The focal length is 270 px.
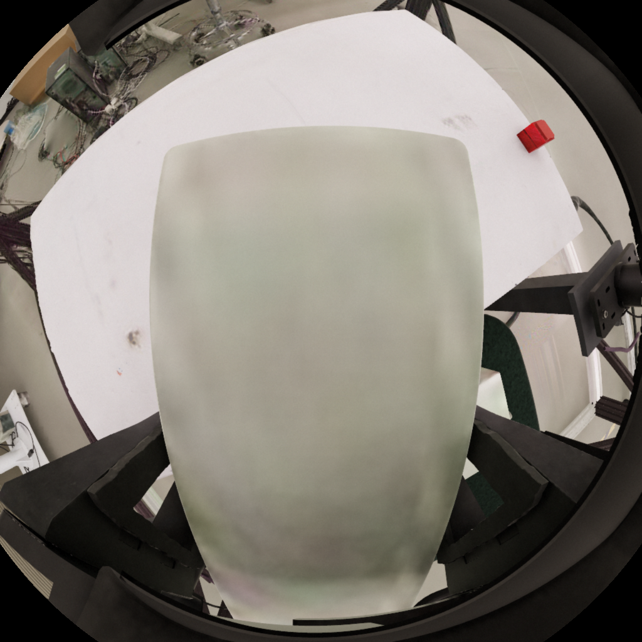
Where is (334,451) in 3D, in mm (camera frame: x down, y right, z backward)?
(28, 3, -53)

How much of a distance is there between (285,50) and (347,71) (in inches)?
4.10

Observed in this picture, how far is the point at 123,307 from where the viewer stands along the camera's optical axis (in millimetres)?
253

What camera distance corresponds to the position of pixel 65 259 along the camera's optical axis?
0.252 metres

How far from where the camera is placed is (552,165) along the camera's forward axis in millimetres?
245

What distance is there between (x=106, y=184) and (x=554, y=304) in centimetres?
74.7

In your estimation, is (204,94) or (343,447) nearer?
(343,447)

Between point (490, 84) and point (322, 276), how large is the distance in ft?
1.548

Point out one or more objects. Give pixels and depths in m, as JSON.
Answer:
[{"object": "red building block", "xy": [545, 135], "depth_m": 0.199}, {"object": "large rectangular box", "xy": [285, 251], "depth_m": 0.049}]

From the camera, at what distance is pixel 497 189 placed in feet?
0.815

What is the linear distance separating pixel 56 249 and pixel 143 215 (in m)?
0.192

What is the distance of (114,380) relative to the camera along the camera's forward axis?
259 mm

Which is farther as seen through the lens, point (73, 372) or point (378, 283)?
point (73, 372)

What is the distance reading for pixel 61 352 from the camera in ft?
0.839

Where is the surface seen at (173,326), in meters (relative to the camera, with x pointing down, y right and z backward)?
(0.001, -0.031, -0.050)

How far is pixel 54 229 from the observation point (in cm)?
25.3

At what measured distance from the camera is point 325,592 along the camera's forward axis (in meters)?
0.057

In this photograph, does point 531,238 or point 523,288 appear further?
point 523,288
